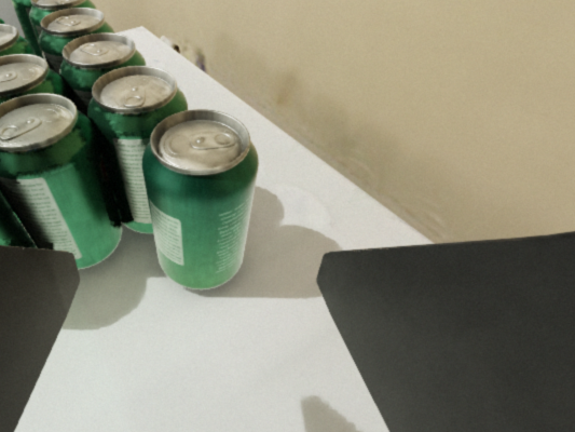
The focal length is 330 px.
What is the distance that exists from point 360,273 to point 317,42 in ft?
1.207

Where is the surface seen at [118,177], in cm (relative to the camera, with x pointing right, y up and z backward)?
(-12.1, 2.7, -20.6)

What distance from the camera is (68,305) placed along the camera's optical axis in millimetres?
79

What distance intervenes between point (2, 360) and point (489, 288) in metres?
0.082

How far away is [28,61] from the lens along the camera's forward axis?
19.7cm

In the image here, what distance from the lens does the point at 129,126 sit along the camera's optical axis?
0.179 metres

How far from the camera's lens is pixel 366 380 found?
86 millimetres

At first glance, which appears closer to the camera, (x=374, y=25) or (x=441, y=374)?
(x=441, y=374)

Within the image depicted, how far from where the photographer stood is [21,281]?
55 millimetres

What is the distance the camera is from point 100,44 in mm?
226

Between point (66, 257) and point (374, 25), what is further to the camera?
point (374, 25)

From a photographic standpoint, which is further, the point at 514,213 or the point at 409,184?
the point at 409,184

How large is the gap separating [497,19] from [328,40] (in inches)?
5.86

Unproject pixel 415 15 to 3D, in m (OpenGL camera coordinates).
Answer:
(0.090, 0.164, -0.318)

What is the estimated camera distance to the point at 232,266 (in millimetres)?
229

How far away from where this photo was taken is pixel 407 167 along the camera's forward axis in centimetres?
38.7

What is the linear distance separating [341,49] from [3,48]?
315 mm
